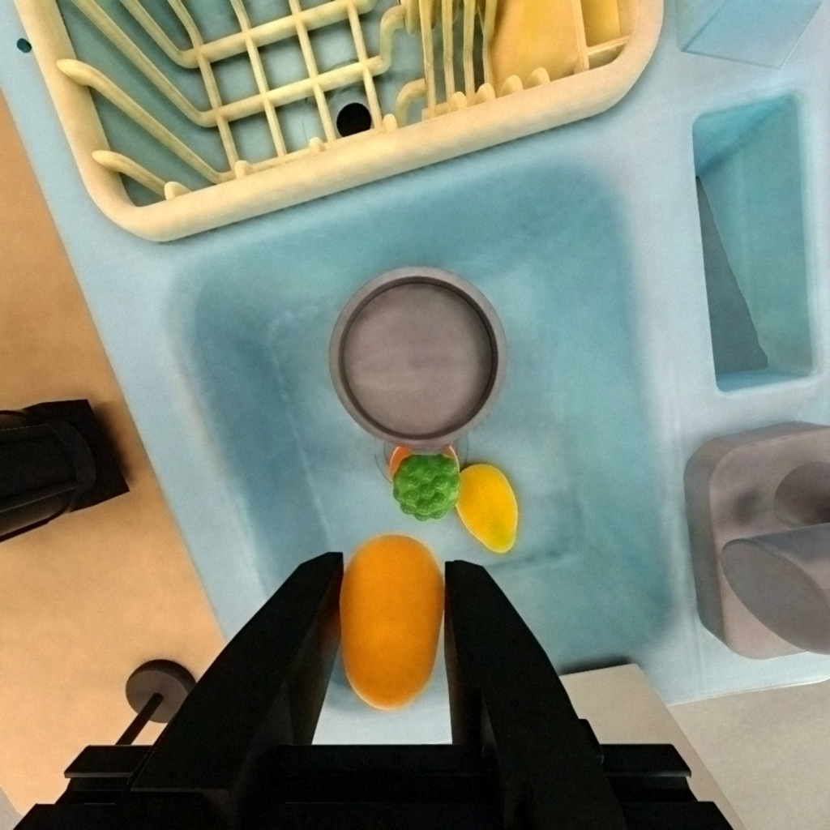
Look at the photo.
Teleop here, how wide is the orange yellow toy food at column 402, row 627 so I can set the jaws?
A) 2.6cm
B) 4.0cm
A

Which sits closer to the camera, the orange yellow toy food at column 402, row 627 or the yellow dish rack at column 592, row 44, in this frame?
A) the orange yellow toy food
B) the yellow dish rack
A

